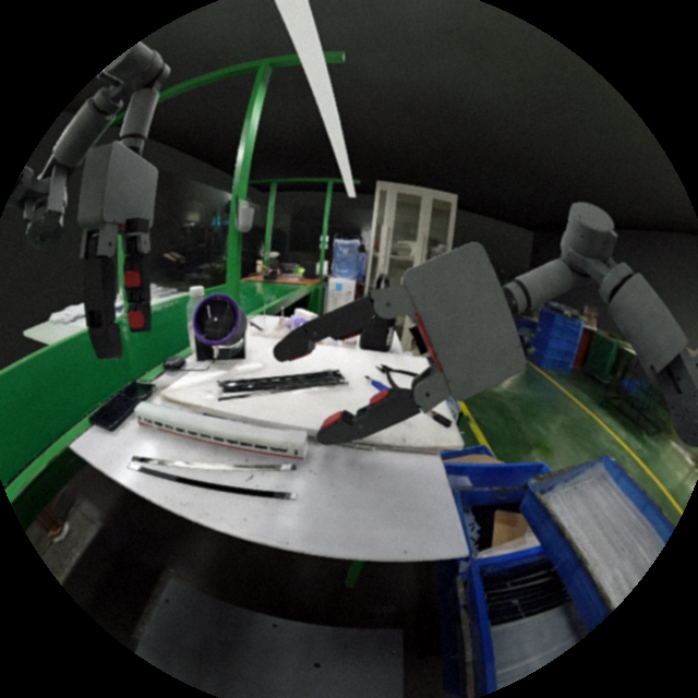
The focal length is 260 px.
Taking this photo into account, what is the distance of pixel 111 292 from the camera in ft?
0.76

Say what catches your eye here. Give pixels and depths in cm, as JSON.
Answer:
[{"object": "loose strip", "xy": [242, 468], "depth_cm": 30.0}, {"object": "blue crate", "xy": [605, 467], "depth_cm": 37.6}, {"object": "long white railway carriage", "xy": [268, 436], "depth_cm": 32.4}]

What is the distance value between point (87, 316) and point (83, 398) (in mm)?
301

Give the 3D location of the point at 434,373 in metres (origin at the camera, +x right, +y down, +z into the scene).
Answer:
(0.104, 0.030, 0.300)

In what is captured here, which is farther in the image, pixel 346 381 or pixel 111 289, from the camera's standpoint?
pixel 346 381

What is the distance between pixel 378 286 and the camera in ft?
2.55

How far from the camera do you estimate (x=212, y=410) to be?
15.35 inches

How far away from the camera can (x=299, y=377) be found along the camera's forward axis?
0.53 metres

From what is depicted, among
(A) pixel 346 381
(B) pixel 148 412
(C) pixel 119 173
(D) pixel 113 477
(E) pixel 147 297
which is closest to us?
(C) pixel 119 173

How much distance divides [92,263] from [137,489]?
29.5 centimetres

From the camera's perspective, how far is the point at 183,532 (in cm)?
71.6

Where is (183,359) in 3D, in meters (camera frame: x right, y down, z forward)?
(-0.405, 0.025, 0.540)

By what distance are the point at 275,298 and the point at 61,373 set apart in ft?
3.93

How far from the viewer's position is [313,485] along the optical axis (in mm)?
295

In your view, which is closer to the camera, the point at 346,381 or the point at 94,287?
the point at 94,287

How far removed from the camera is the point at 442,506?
0.27 meters

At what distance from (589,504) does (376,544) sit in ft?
1.77

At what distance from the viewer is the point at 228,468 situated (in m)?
0.29
